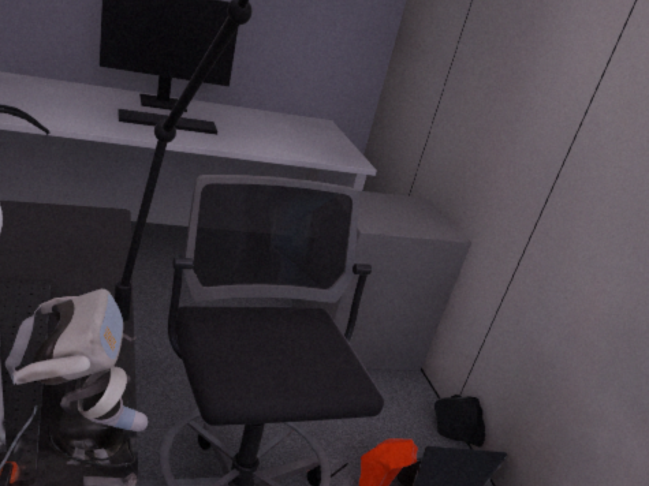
In reality, the white gadget is 0.186m wide.
